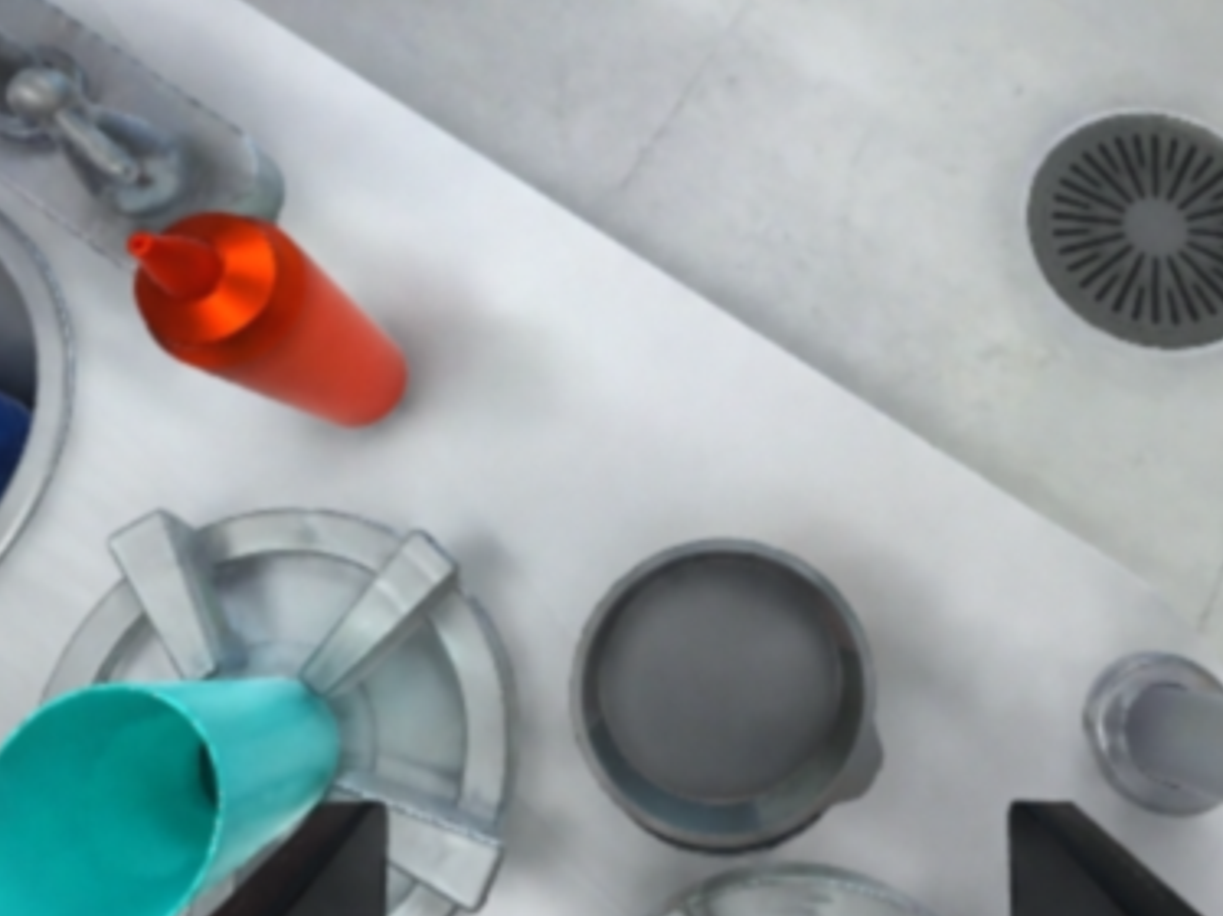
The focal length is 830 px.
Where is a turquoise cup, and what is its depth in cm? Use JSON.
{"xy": [93, 848], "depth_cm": 17.9}
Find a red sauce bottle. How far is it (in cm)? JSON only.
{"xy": [227, 269], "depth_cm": 17.2}
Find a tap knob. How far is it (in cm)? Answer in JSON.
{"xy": [152, 188], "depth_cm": 24.2}
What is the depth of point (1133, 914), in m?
0.077
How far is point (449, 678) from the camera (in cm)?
23.2
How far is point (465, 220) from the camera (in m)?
0.272
